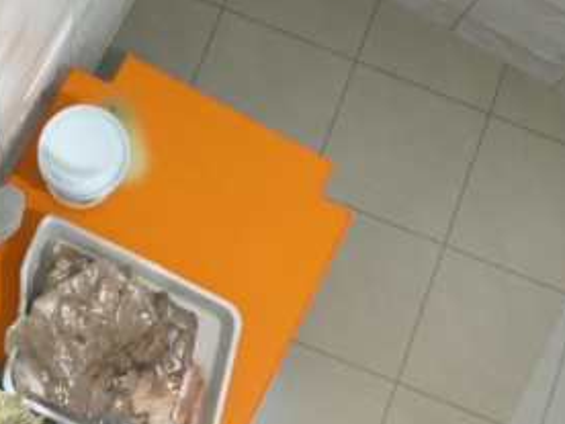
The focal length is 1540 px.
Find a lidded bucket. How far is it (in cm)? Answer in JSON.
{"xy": [89, 173], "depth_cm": 306.0}
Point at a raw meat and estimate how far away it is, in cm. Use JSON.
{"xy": [123, 338], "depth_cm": 308.0}
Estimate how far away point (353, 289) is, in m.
3.946
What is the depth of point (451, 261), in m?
3.987
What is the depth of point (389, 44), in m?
4.125
